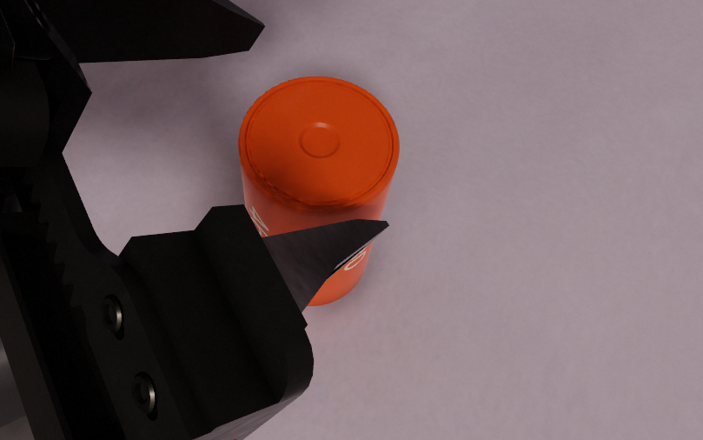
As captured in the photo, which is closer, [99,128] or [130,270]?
[130,270]

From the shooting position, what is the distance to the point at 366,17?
309 mm

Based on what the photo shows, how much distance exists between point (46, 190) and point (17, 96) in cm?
1.9

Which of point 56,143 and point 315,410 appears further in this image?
point 315,410

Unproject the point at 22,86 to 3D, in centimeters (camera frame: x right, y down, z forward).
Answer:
(-4.5, -1.8, 8.3)

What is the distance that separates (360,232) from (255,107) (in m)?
0.057

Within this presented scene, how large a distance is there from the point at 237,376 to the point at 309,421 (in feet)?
0.483

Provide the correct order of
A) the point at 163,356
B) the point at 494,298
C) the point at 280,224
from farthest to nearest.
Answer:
the point at 494,298, the point at 280,224, the point at 163,356

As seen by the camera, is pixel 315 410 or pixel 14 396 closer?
pixel 315 410

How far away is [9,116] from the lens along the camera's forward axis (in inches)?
3.20

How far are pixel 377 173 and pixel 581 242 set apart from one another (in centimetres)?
12.7

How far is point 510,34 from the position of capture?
1.025ft

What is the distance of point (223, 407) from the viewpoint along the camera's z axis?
79 mm

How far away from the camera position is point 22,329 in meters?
0.091

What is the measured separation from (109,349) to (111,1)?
0.353 ft

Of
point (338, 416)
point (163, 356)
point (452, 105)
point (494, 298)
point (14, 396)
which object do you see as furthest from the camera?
point (14, 396)

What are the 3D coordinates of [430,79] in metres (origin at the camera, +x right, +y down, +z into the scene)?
(0.037, -0.066, 0.295)

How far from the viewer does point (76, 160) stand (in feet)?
0.850

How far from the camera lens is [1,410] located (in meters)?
0.775

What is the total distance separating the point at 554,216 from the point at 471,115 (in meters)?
0.059

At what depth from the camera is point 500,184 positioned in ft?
0.896

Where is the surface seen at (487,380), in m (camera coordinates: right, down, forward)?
(0.050, 0.059, 0.235)

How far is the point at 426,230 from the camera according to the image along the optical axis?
0.853ft
